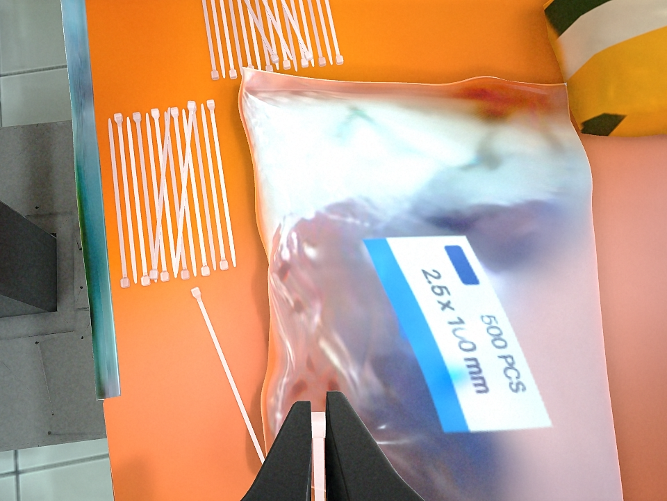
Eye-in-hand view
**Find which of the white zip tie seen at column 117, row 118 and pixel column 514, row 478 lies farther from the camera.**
the white zip tie seen at column 117, row 118

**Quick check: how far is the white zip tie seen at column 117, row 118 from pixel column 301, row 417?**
0.262 meters

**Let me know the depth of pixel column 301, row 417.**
0.100 meters

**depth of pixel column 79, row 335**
0.820 meters

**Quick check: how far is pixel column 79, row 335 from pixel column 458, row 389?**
0.723 meters

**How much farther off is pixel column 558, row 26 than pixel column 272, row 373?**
0.063 meters

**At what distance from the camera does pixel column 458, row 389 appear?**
0.238 meters

